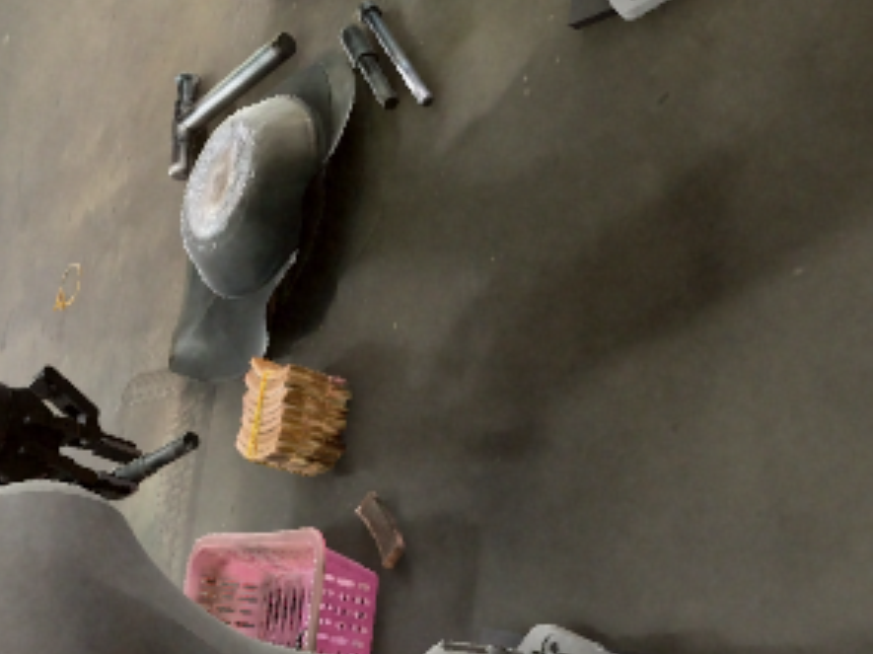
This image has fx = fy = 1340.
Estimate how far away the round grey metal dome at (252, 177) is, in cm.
126.8
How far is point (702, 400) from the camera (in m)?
0.793
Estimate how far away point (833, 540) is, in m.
0.699
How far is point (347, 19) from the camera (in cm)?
125.4
